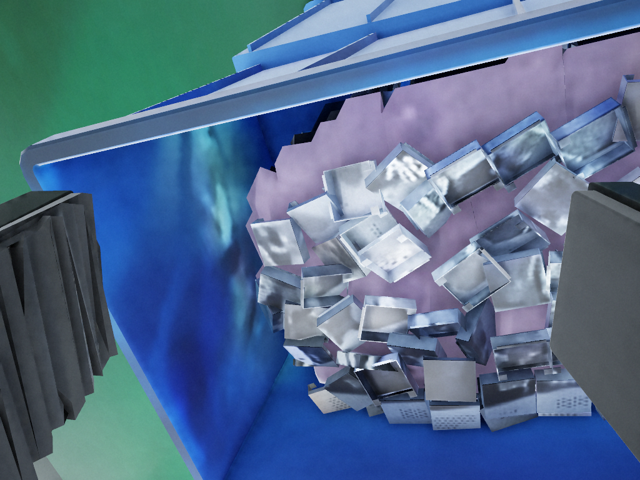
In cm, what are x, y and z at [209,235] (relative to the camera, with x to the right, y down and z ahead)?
(-10.9, -0.5, 51.1)

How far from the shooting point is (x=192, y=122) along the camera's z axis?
0.29 m

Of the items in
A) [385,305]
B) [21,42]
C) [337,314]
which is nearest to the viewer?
[385,305]

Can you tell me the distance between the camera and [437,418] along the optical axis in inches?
18.24

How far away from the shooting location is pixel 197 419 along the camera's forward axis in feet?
1.55

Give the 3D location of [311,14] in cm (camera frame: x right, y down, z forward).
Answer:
(-1.3, -33.6, 77.5)

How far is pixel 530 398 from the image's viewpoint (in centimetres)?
43.2

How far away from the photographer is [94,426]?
1788 mm

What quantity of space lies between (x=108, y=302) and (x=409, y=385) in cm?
26.5

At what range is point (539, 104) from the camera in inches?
14.60

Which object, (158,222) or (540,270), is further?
(158,222)

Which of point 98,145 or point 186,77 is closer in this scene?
point 98,145

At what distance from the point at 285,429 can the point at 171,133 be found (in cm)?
34.8

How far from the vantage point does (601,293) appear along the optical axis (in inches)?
2.73

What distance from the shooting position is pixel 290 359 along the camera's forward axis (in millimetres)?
624

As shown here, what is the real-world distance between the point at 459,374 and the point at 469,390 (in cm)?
1.8

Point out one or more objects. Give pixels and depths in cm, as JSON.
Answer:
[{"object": "grey metal box", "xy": [278, 234], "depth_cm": 44.9}]

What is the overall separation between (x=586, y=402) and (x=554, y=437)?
40 millimetres
